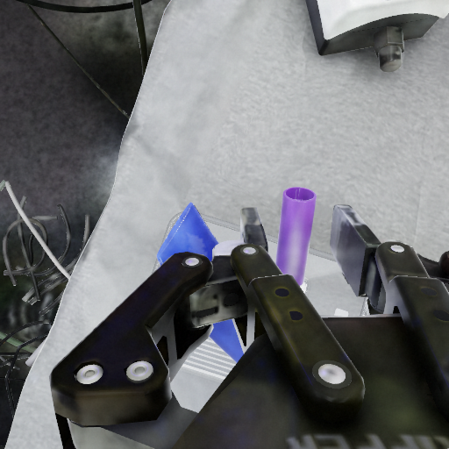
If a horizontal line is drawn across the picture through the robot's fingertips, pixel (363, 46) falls above it.
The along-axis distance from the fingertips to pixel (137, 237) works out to 7.8 cm.
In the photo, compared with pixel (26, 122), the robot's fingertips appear lower.
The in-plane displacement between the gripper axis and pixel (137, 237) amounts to 8.7 cm left and 4.4 cm down.
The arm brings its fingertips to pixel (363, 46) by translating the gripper 7.0 cm right, 7.1 cm up and 14.3 cm forward.
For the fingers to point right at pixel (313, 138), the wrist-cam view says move up.
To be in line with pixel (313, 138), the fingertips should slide 3.3 cm right.
